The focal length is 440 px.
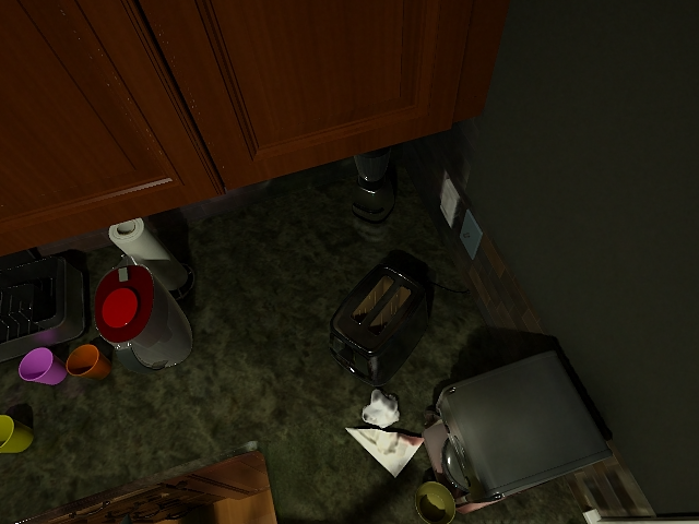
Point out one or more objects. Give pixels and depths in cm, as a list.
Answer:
- black toaster (369,340): 97.6 cm
- coffee maker (492,424): 71.3 cm
- dark blender (378,209): 129.8 cm
- orange cup (82,360): 114.7 cm
- black dish rack (63,329): 114.0 cm
- white napkin (399,450): 100.8 cm

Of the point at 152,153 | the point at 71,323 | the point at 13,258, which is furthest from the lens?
the point at 13,258

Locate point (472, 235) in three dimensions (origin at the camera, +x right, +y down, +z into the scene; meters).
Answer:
(0.294, -0.064, 1.060)

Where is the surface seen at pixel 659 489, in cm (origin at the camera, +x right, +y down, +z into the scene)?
(46.9, 34.5, 67.1)

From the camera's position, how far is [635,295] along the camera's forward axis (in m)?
0.597

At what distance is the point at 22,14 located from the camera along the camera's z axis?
478 millimetres

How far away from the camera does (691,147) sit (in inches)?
17.87

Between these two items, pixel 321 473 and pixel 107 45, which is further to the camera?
pixel 321 473

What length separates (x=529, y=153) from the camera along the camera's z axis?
742 mm

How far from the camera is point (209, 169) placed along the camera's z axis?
2.400 feet

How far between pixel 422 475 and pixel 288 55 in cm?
89.2

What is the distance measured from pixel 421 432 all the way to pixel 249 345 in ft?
1.609

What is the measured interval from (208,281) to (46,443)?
0.551 metres

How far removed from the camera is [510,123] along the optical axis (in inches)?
30.35

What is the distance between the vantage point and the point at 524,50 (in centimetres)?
67.3

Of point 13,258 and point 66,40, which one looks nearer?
point 66,40

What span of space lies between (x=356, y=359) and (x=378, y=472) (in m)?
0.256

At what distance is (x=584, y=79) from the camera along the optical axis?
1.870ft
